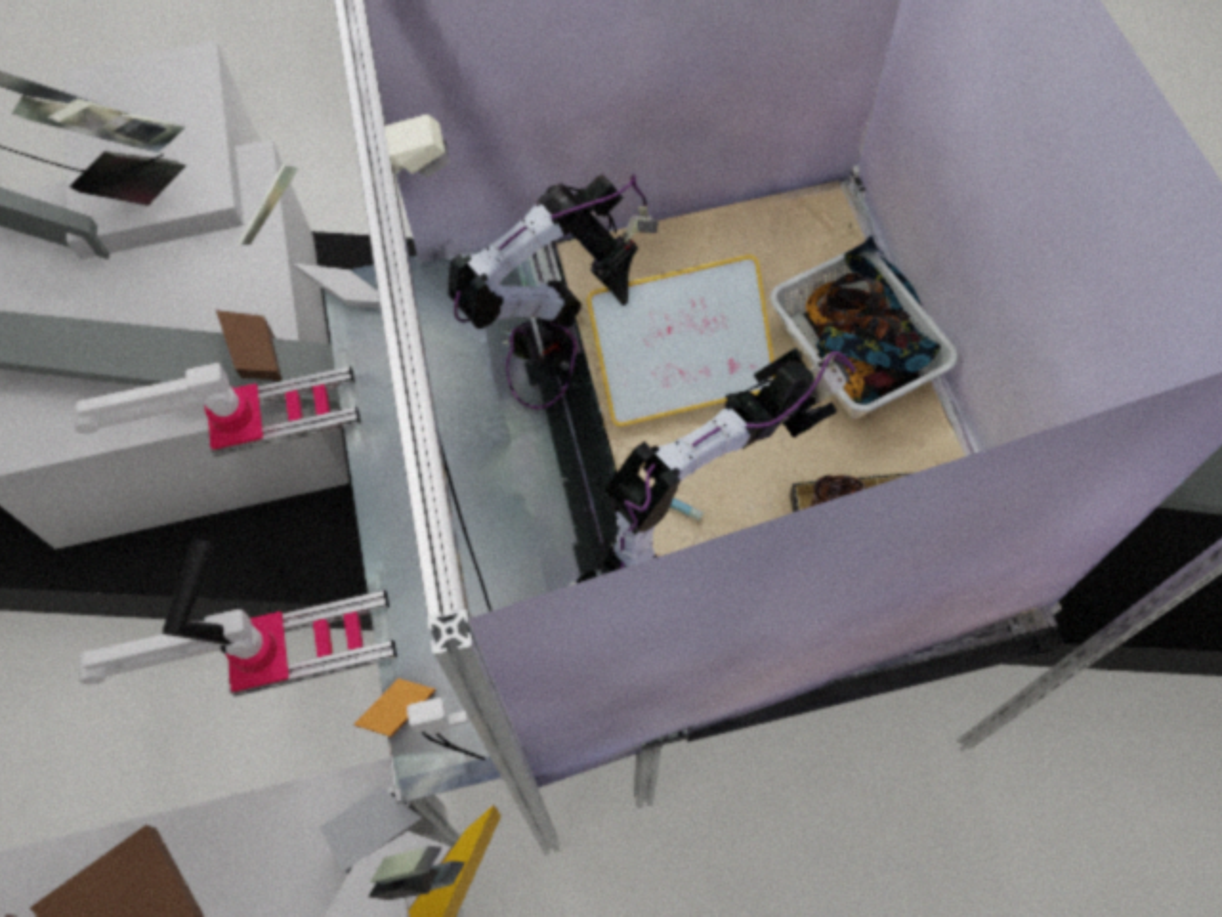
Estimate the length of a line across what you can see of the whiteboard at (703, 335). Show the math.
Actual size ≈ 35.6 cm
Edge pixels: (599, 359), (767, 321)
Apparent size = √((767 − 599)² + (359 − 321)²) = 172 px
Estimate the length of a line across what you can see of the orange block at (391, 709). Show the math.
Actual size ≈ 12.0 cm
Edge pixels: (370, 731), (417, 684)
Apparent size = √((417 − 370)² + (731 − 684)²) = 66 px
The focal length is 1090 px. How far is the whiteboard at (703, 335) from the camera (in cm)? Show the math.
Distance from the camera = focal length × actual size / apparent size = 1090 × 35.6 / 172 = 225.6 cm
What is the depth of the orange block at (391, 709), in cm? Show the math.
Distance from the camera = focal length × actual size / apparent size = 1090 × 12.0 / 66 = 198.2 cm
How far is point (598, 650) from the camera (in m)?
1.420
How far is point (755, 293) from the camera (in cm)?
223.7
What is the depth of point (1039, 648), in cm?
211.1
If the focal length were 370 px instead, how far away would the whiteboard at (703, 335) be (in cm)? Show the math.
Distance from the camera = focal length × actual size / apparent size = 370 × 35.6 / 172 = 76.6 cm
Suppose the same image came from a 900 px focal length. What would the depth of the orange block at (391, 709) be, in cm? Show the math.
Distance from the camera = focal length × actual size / apparent size = 900 × 12.0 / 66 = 163.6 cm
